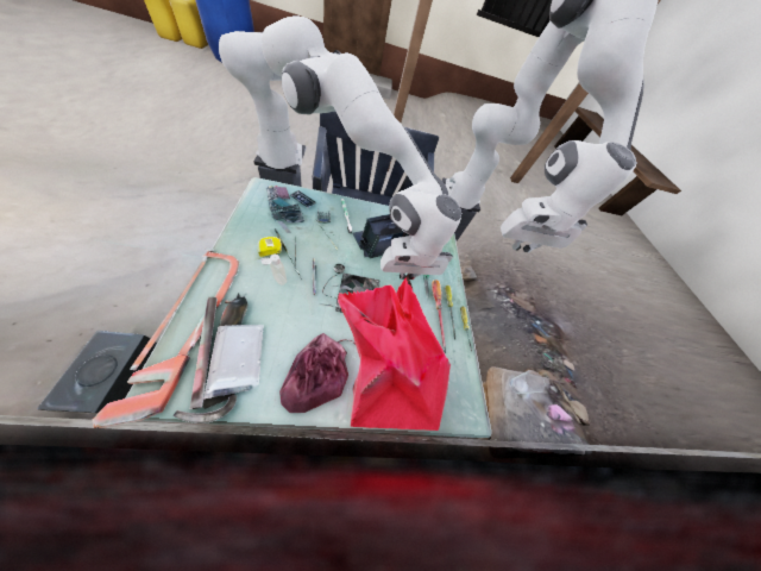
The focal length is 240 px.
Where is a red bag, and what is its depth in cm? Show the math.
Location: (413, 399)
Edge pixels: (389, 285), (404, 429)
Span in the image = sqrt((404 - 389)^2 + (429 - 285)^2) = 145 px
Real span ≈ 27.9 cm
Depth = focal length * real span / span in the image = 240 * 27.9 / 145 = 46.2 cm
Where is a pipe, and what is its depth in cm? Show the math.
Location: (206, 332)
Edge pixels: (195, 408), (213, 297)
Span in the image = sqrt((213 - 195)^2 + (408 - 297)^2) = 112 px
Real span ≈ 26.2 cm
Depth = focal length * real span / span in the image = 240 * 26.2 / 112 = 56.1 cm
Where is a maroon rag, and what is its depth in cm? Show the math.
Location: (325, 377)
Edge pixels: (292, 364), (344, 386)
Span in the image = sqrt((344 - 292)^2 + (386 - 364)^2) = 56 px
Real span ≈ 14.0 cm
Depth = focal length * real span / span in the image = 240 * 14.0 / 56 = 60.0 cm
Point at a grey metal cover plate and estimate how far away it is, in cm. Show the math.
Location: (243, 340)
Edge pixels: (231, 393), (236, 326)
Span in the image = sqrt((236 - 231)^2 + (393 - 326)^2) = 67 px
Real span ≈ 15.8 cm
Depth = focal length * real span / span in the image = 240 * 15.8 / 67 = 56.6 cm
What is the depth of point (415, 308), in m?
0.523
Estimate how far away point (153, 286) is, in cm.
135.5
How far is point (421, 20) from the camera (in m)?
1.602
